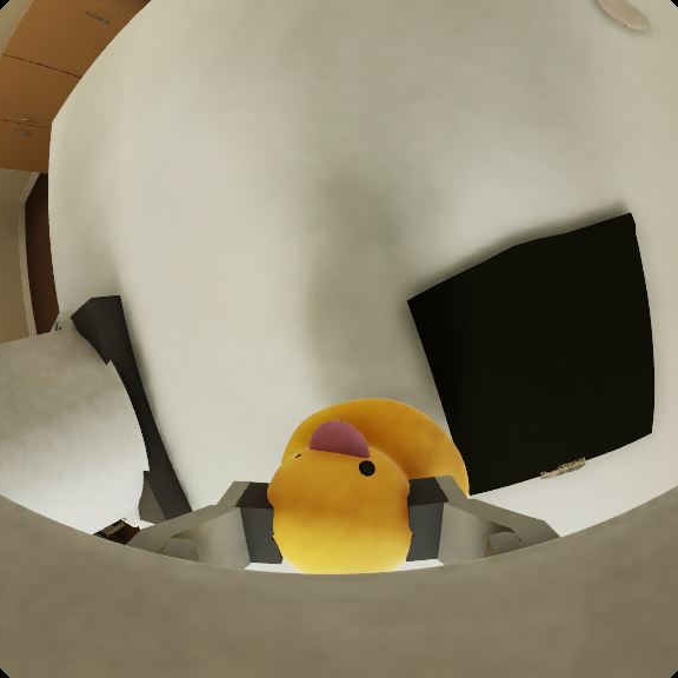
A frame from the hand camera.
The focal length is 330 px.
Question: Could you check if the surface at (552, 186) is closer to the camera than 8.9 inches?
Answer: yes

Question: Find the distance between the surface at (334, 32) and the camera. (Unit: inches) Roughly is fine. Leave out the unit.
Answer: 5

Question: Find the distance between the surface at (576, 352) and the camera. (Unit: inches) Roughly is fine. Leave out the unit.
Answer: 4

